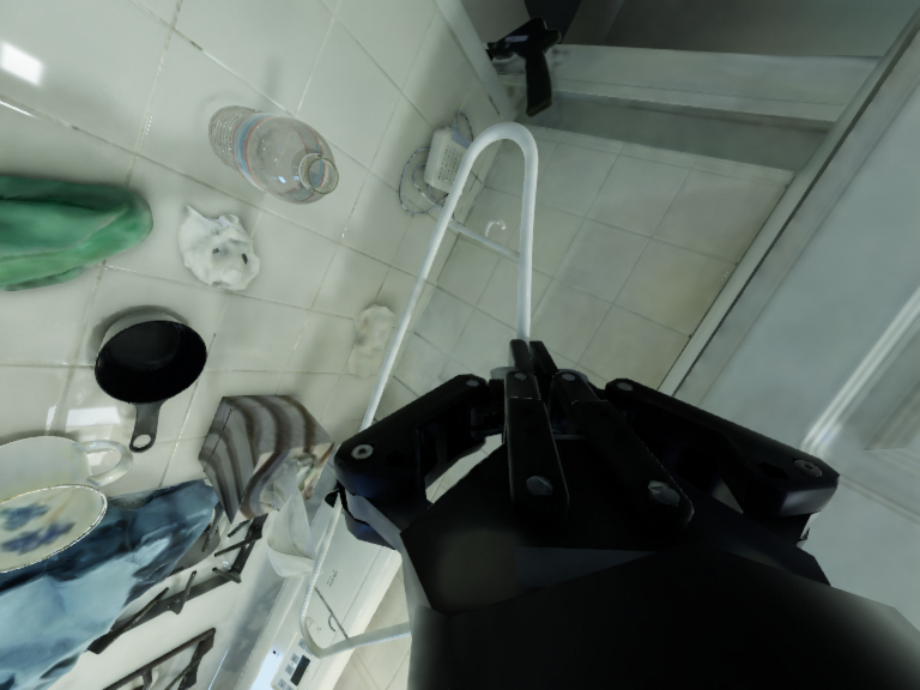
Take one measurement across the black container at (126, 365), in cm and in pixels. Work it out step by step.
Actual span: about 8.6 cm
Edge pixels: (100, 348), (173, 397)
Span in the image = sqrt((173 - 100)^2 + (397 - 348)^2) = 88 px
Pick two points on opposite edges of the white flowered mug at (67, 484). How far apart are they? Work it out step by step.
Actual span: about 10.5 cm
Edge pixels: (67, 438), (67, 547)
Span in the image = 547 - 438 = 109 px
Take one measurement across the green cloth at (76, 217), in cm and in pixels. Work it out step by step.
Actual span: about 8.2 cm
Edge pixels: (76, 183), (76, 277)
Span in the image = 277 - 183 = 94 px
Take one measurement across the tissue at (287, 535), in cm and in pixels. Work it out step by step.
Actual span: about 12.1 cm
Edge pixels: (276, 477), (296, 577)
Span in the image = sqrt((296 - 276)^2 + (577 - 477)^2) = 102 px
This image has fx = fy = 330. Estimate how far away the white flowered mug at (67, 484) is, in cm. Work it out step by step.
Depth = focal length * actual span / span in the image = 330 * 10.5 / 109 = 31.8 cm
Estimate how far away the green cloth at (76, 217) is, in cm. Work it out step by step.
Depth = focal length * actual span / span in the image = 330 * 8.2 / 94 = 28.8 cm
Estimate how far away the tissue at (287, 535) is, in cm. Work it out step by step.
Depth = focal length * actual span / span in the image = 330 * 12.1 / 102 = 39.1 cm
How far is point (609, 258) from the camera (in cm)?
52.5
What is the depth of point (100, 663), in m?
0.540
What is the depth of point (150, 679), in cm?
61.1
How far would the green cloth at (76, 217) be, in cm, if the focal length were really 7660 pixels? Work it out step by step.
Depth = focal length * actual span / span in the image = 7660 * 8.2 / 94 = 668.2 cm
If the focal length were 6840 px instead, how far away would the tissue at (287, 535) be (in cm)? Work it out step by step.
Depth = focal length * actual span / span in the image = 6840 * 12.1 / 102 = 811.4 cm
